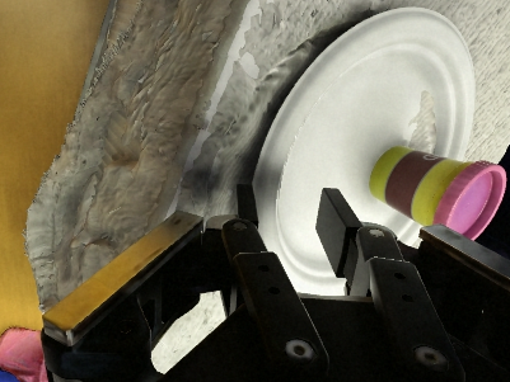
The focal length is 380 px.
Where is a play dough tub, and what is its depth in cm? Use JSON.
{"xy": [402, 180], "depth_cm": 22.1}
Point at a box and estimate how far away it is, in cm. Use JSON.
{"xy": [210, 89], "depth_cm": 16.0}
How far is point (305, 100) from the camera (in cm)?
17.0
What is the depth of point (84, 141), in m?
0.244
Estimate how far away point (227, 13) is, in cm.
15.5
